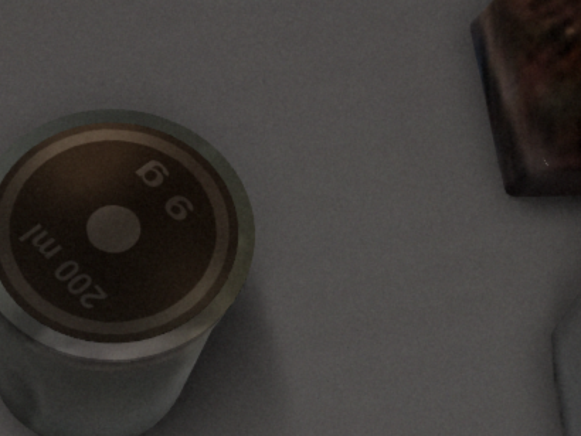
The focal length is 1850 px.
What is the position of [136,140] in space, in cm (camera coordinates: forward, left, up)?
(29.0, 2.4, 1.2)

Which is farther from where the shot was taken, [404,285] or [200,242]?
[404,285]

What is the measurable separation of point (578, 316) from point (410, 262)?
3.7 centimetres

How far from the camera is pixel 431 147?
35.3 cm

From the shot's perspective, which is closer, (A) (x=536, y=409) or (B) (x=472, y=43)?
(A) (x=536, y=409)

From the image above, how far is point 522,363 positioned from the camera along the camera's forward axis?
0.334 metres

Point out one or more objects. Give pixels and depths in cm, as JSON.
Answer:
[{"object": "coffee pod", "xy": [91, 259], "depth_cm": 28.0}]

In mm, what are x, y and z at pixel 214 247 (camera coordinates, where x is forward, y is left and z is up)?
(283, 12, -4)

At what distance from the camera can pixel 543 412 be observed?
330 millimetres

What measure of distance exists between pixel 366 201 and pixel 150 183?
0.225 feet

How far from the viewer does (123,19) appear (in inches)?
14.05

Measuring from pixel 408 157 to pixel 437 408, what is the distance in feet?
0.167

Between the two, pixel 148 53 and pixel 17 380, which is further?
pixel 148 53

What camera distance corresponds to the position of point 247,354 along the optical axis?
0.327m

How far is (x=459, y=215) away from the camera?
34.7 centimetres

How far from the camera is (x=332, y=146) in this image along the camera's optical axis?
1.148 ft

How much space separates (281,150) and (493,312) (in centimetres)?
5.0

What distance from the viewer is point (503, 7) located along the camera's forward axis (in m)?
0.354
